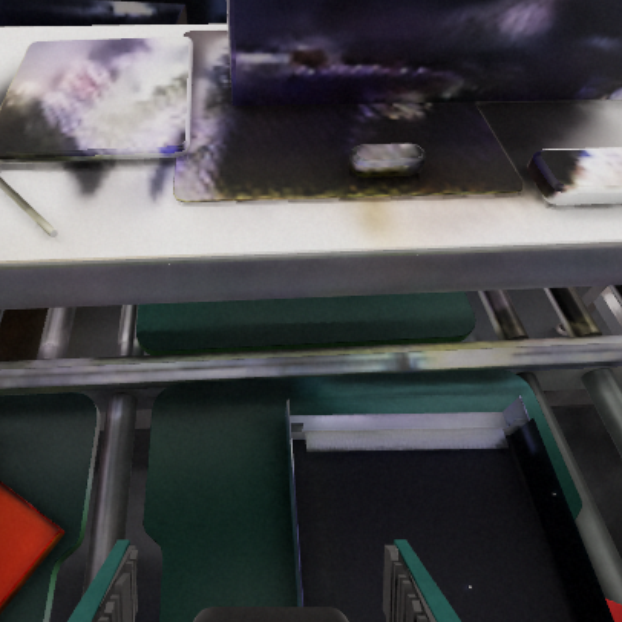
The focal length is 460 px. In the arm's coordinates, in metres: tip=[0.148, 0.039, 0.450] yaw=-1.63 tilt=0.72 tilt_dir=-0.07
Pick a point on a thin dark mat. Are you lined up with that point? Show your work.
Thin dark mat: at (279, 141)
Going straight down, the gripper lands at: (253, 621)
Gap right in the picture ≈ 0.015 m
Gap up in the picture ≈ 0.254 m
Picture right, in the arm's axes = (cos(yaw), sin(yaw)) = (cos(-1.63), sin(-1.63)) = (-0.059, -0.998)
Picture up, in the arm's axes = (-sin(yaw), cos(yaw)) = (0.998, -0.059)
Move = gap right * picture right + gap up * picture up = 0.015 * (-0.059, -0.998) + 0.254 * (0.998, -0.059) = (0.253, -0.030) m
New position = tip + move = (0.148, 0.039) + (0.253, -0.030) = (0.401, 0.009) m
Distance to move = sqrt(0.253^2 + (-0.030)^2) = 0.255 m
Lined up (within 0.02 m)? 0.255 >= 0.02, so no
